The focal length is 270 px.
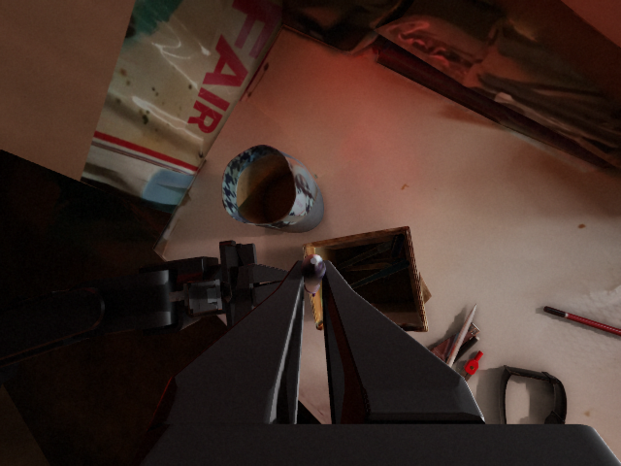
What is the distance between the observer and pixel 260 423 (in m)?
0.040

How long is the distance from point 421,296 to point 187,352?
151.1 centimetres

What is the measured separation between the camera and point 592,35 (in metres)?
0.352

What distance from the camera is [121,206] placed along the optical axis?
5.478ft

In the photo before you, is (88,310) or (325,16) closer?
(88,310)

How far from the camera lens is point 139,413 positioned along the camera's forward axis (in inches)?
59.28

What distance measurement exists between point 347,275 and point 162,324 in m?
0.288

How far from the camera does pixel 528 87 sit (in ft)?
1.240

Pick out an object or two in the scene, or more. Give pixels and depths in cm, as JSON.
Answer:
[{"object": "white pointed stick", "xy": [457, 344], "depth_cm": 39.6}, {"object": "houndstooth cylinder", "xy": [272, 185], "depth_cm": 52.1}, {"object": "black wristwatch", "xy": [560, 395], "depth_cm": 35.3}]

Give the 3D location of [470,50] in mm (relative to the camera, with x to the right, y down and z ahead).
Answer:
(240, -274, 402)

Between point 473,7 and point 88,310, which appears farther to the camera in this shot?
point 473,7

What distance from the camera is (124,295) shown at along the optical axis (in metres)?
0.276

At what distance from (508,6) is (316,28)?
1.018 ft

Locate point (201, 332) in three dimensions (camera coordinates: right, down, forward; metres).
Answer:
(-0.580, 0.528, 1.420)

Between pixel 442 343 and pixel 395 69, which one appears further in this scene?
pixel 395 69

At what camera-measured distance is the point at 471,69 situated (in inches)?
15.97

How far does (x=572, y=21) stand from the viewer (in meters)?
0.359

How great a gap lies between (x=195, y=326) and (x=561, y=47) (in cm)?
162.3
